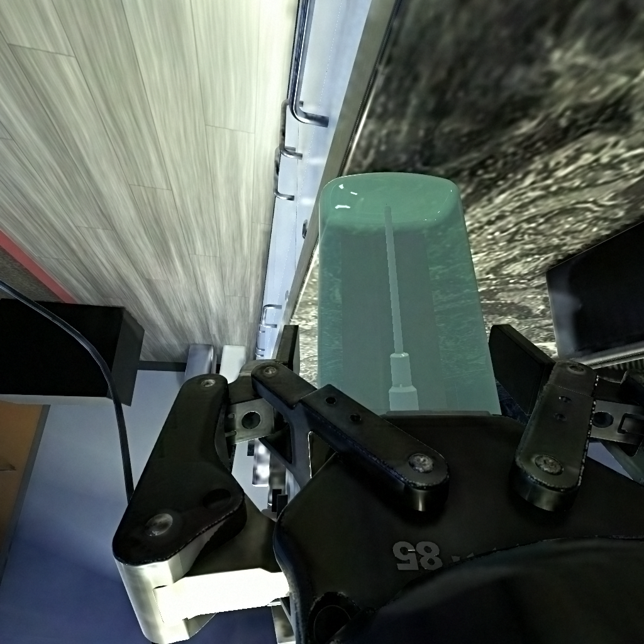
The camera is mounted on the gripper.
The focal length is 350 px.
nearer the camera? the point at <540, 323> or the point at <533, 204>
the point at <533, 204>

At what distance from the camera does the point at <272, 71> appear? Don't use digits.
ninety-two centimetres

Work out how far the point at <638, 331> is from the camera's viewpoint. Don't use digits.
twenty centimetres

What's the camera's distance to the point at <527, 140>? Don't use digits.
sixteen centimetres

Estimate how far from the lens the point at <59, 188> is. Don't use digits.
one hundred thirty-two centimetres

How far into the scene is the point at <76, 119>, counting from the camera? Don't use digits.
one hundred five centimetres

